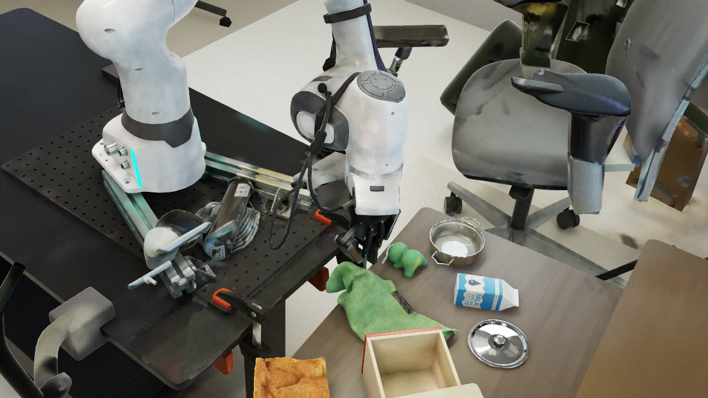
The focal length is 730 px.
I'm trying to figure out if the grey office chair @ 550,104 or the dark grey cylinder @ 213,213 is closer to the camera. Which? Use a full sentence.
Of the grey office chair @ 550,104 and the dark grey cylinder @ 213,213, the shallower in depth is the dark grey cylinder.
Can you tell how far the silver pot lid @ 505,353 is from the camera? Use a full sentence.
The estimated depth of the silver pot lid @ 505,353 from the camera is 1.16 m.
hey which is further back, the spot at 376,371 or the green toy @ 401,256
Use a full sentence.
Between the spot at 376,371 and the green toy @ 401,256, the one lying at greater depth is the green toy @ 401,256.
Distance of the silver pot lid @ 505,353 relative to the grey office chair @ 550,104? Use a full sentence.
The actual distance between the grey office chair @ 550,104 and the silver pot lid @ 505,353 is close to 0.65 m.
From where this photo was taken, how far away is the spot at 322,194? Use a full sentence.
The distance from the camera to the spot at 322,194 comes out to 1.44 m.
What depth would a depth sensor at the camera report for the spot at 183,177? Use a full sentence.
The z-distance from the camera to the spot at 183,177 is 1.32 m.
